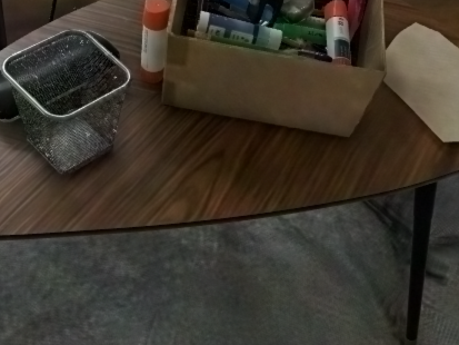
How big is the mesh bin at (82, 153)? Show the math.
True span ≈ 13.2 cm
Edge pixels: (47, 38), (102, 155)
Apparent span = √((102 - 47)² + (155 - 38)²) = 129 px
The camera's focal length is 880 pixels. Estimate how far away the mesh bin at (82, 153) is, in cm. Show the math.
Distance from the camera = focal length × true span / apparent span = 880 × 13.2 / 129 = 90.0 cm
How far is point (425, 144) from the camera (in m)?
1.018
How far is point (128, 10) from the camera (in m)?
1.083
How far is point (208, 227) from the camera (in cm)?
146.7
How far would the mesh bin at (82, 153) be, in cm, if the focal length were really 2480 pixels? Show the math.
Distance from the camera = focal length × true span / apparent span = 2480 × 13.2 / 129 = 253.8 cm
